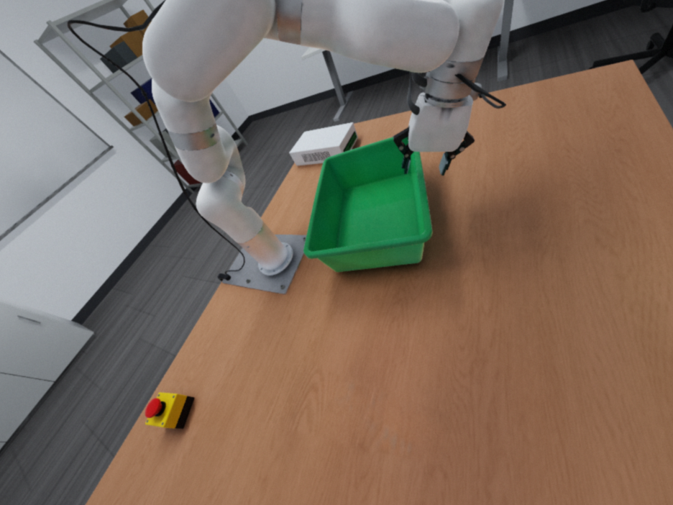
**Question:** How far is it from the control box at (341, 134) over to the green bin at (365, 183)?
A: 19 cm B: 29 cm
**Answer:** B

**Question:** distance from camera to the spot at pixel (420, 398)?
A: 22 cm B: 46 cm C: 97 cm D: 207 cm
**Answer:** B

**Question:** For my depth test, please say which of the control box at (341, 134) and the stop button at (171, 409) is the farther object.
A: the stop button B: the control box
**Answer:** B

